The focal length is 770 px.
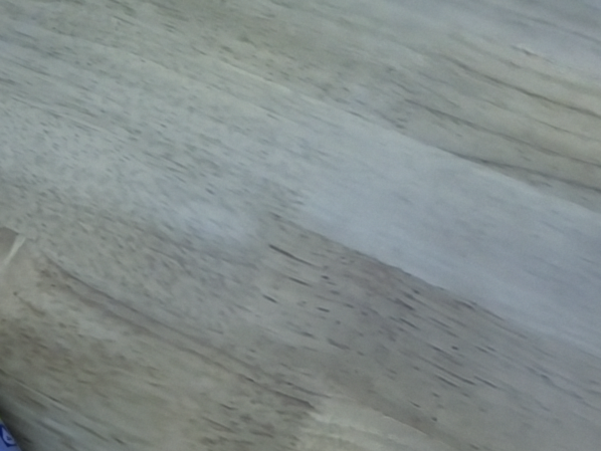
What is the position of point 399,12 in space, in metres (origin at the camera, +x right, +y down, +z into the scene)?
(0.041, -0.088, 0.322)

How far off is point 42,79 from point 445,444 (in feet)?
0.752

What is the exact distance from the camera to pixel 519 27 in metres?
0.308

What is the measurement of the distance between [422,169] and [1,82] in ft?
0.619

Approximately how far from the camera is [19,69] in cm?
35.3

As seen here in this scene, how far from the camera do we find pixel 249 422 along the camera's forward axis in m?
0.290

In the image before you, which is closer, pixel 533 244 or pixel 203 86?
pixel 533 244

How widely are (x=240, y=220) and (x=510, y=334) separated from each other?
114 millimetres

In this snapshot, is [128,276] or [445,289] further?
[128,276]

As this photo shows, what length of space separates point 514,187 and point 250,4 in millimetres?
138

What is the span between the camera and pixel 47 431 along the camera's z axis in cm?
30.6

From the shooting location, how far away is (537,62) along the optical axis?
303mm

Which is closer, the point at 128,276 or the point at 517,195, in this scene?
the point at 517,195

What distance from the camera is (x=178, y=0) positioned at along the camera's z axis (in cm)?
34.6

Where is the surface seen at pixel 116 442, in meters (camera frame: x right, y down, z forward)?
(-0.070, 0.083, 0.299)

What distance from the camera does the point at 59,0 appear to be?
0.359 metres

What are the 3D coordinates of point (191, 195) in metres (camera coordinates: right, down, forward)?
(-0.044, -0.012, 0.320)

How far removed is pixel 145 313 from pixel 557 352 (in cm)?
15.9

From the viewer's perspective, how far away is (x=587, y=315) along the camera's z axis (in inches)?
10.73

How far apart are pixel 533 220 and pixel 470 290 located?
0.118 feet

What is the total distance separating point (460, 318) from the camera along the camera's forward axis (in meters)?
0.282
